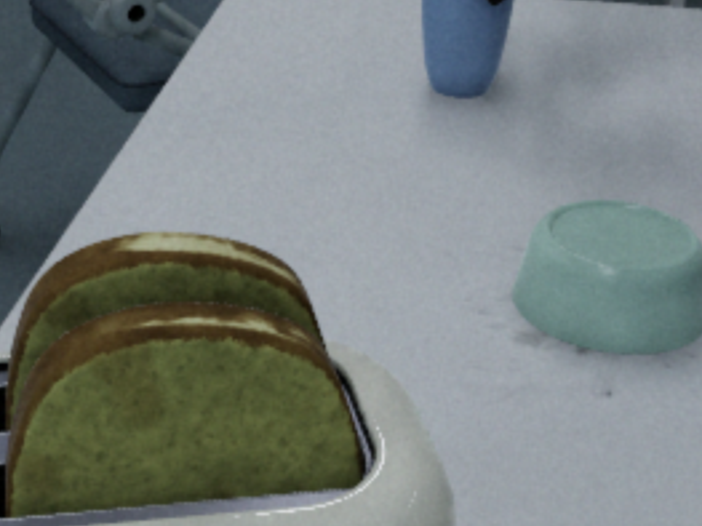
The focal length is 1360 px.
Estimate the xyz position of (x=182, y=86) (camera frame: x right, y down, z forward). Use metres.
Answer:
(-0.138, -0.145, 1.111)

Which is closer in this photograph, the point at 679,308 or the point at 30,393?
the point at 30,393

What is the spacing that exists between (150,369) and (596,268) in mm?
438

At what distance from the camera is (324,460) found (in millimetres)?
403

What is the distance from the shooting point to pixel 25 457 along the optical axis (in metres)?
0.380

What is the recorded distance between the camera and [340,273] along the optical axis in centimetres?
84.6

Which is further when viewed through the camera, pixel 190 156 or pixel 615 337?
pixel 190 156

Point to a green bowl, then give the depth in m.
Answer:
(641, 268), 0.770 m

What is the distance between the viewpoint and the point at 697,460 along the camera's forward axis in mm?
696

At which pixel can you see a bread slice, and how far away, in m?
[201, 361], 0.382 m

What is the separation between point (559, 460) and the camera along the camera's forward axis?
0.690 meters

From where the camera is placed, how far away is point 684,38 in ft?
4.165

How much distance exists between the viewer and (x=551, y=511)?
2.147ft

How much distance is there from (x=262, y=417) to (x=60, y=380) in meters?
0.059

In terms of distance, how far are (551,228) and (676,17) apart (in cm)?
59.0

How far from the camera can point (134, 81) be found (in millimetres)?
1919

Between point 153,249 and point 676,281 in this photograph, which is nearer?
point 153,249

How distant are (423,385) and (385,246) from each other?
15.9cm

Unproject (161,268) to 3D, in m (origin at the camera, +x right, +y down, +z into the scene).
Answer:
(-0.057, 0.002, 0.408)
